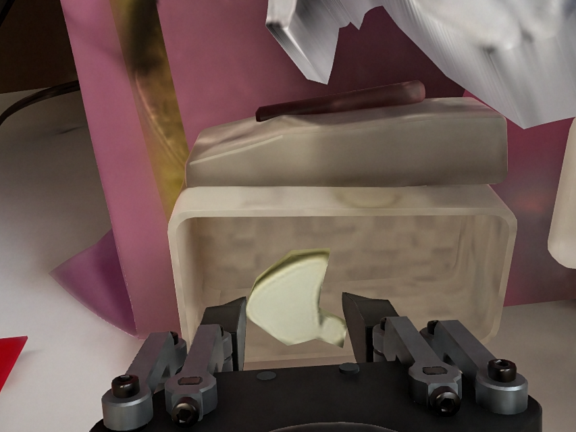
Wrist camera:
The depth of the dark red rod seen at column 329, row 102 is 25 cm.
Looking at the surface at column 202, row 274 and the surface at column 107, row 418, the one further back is the surface at column 202, row 274.
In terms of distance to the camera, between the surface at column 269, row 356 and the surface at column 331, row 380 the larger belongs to the surface at column 269, row 356.
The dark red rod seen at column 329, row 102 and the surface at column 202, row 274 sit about 11 cm from each other.
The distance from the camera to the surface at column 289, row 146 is 23 cm.
